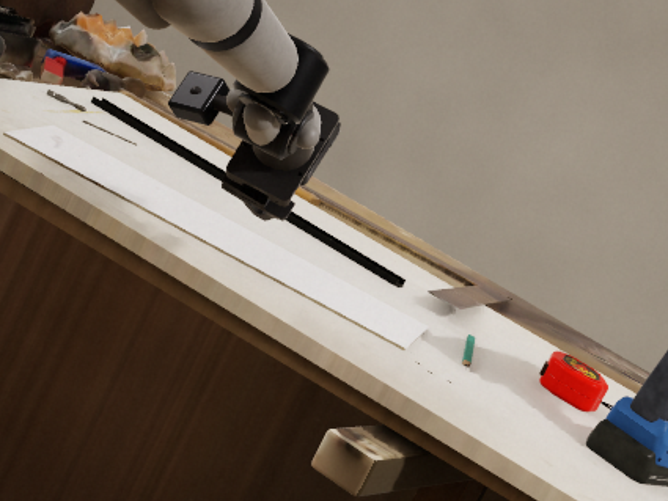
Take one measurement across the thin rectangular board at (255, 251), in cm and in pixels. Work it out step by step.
True size ~ 45.4 cm
Edge pixels: (26, 128), (417, 339)
Size in pixels = sqrt((417 - 26)**2 + (339 - 128)**2) = 444 px
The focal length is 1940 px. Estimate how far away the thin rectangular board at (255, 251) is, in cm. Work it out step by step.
Distance = focal length * true size / size in pixels = 1940 * 45.4 / 444 = 198.4 cm
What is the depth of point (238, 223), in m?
2.056
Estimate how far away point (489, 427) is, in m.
1.764
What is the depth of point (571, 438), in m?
1.869
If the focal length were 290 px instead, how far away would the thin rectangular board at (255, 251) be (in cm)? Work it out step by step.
Distance = focal length * true size / size in pixels = 290 * 45.4 / 444 = 29.7 cm
